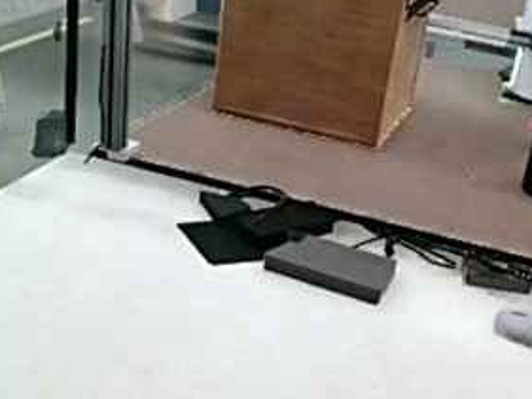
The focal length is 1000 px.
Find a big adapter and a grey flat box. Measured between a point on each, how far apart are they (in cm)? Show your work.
Big adapter: pixel (262, 239), depth ≈ 149.0 cm
Grey flat box: pixel (332, 271), depth ≈ 141.2 cm
Offset in the image plane ≈ 11.4 cm
Depth offset = 149.0 - 141.2 = 7.8 cm
Distance = sqrt(offset in the image plane^2 + depth offset^2) = sqrt(11.4^2 + 7.8^2) = 13.8 cm
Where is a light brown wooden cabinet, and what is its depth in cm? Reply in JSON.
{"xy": [309, 36], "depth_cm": 190.8}
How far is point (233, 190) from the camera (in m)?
1.703
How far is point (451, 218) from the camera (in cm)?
171.1
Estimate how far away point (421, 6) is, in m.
2.003
